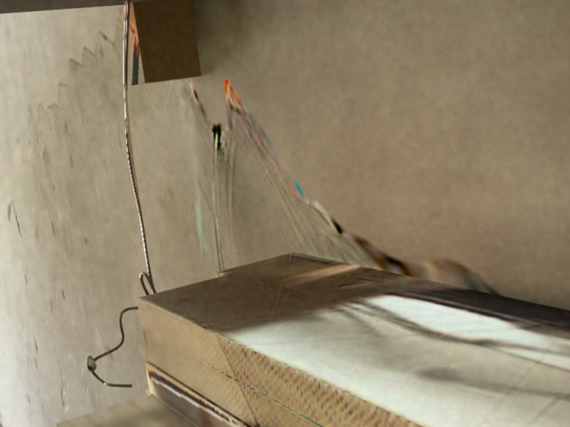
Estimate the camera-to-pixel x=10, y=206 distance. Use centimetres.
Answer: Maybe 193.9 centimetres.
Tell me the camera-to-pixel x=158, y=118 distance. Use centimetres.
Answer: Looks like 104.8 centimetres.
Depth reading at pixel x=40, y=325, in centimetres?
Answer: I'd say 189.7 centimetres.
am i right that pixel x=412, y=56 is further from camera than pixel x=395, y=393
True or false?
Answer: true
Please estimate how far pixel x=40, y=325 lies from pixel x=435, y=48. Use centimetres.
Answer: I get 153.3 centimetres.
